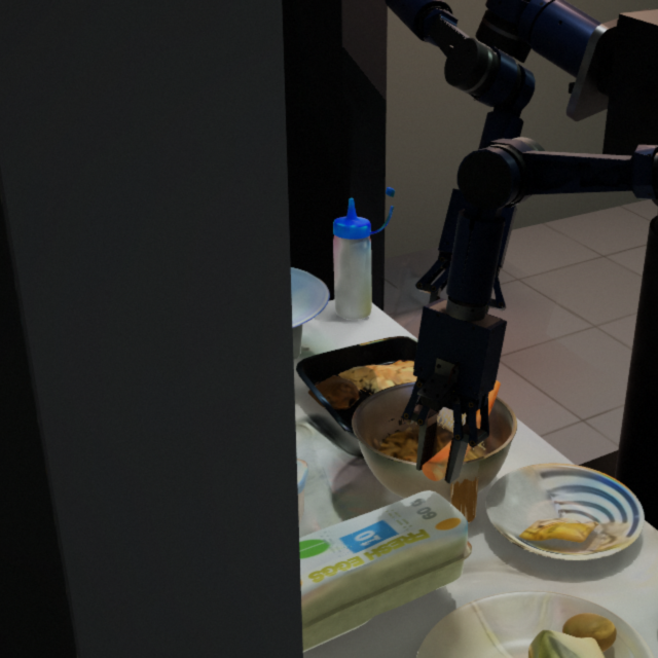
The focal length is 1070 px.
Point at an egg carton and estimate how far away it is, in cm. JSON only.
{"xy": [428, 528], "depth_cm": 116.5}
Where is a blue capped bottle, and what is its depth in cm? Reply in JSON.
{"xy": [360, 289], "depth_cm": 180.7}
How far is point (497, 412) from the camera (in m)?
1.450
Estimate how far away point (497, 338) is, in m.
1.117
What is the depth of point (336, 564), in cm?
111.7
